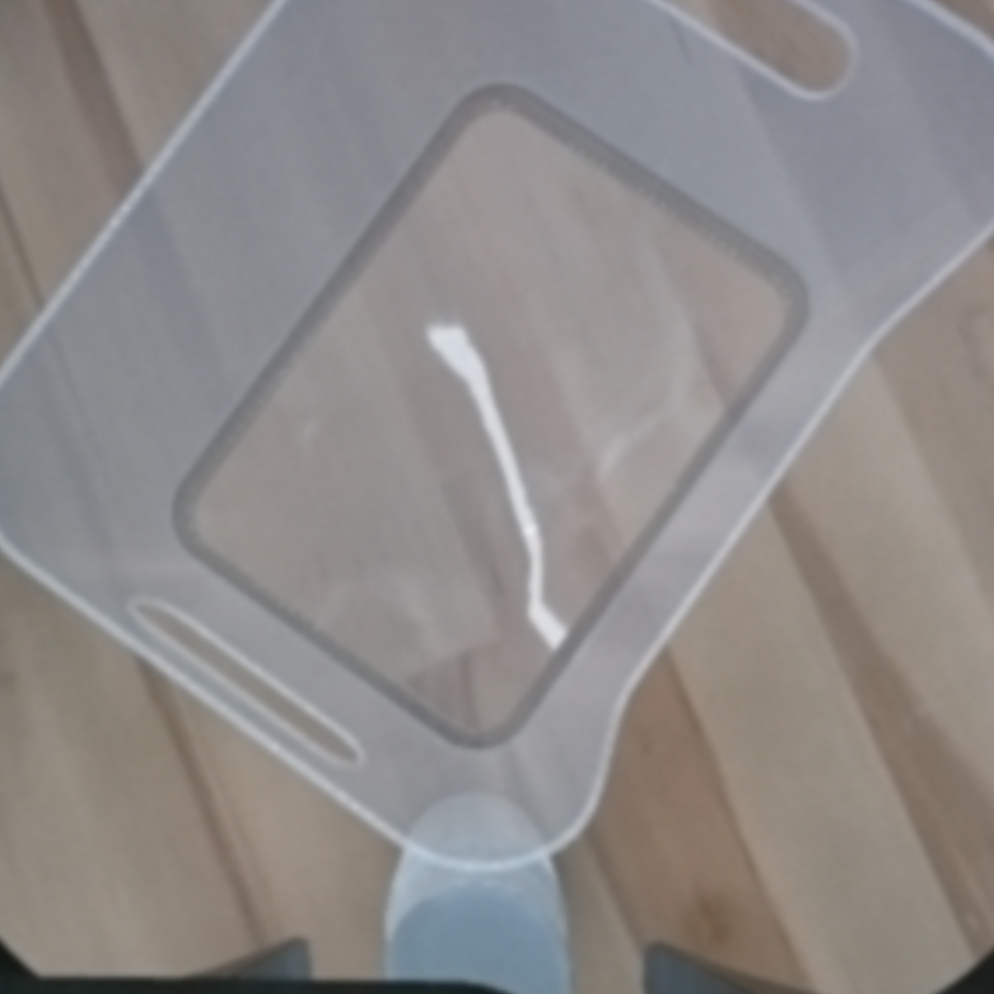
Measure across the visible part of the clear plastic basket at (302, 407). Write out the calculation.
Physical span ≈ 14.7 cm
Edges: (202, 98), (769, 493)
Span in the image = √((769 − 202)² + (493 − 98)²) = 691 px
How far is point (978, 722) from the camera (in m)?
0.220
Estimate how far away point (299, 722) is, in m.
0.225
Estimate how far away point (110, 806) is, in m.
0.225
